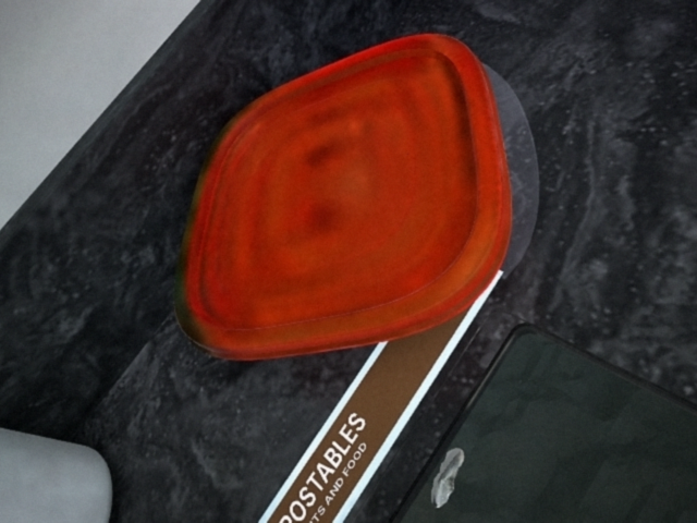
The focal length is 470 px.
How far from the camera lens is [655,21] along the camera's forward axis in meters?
0.237

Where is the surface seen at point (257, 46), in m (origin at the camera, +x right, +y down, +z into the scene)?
(-0.053, -0.124, 0.269)

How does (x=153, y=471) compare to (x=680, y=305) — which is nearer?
(x=680, y=305)

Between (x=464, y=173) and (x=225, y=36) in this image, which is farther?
(x=225, y=36)

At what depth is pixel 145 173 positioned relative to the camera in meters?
0.252

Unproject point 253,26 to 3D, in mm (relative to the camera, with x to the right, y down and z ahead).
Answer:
(-54, -132, 262)

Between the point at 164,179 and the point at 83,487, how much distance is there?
164mm

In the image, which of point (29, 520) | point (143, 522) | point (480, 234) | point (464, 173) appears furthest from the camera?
point (143, 522)

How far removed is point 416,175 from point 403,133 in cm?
2.7

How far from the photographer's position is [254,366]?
0.810ft

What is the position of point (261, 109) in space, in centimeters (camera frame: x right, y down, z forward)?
(-4.9, -8.5, 26.1)

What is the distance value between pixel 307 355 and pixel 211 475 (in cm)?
7.4

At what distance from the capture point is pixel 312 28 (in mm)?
289

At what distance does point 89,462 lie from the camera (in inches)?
9.61

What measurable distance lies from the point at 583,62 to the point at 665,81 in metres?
0.042

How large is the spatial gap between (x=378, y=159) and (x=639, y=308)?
0.119 metres

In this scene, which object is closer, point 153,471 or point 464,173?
point 464,173

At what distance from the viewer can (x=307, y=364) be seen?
0.233m

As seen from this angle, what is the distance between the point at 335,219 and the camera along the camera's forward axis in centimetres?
20.0

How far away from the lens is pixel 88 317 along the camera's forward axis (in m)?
0.261

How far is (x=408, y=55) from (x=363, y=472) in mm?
193

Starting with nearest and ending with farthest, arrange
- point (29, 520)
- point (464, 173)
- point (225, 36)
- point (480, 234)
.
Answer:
point (480, 234), point (464, 173), point (29, 520), point (225, 36)

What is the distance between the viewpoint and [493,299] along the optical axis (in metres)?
0.206
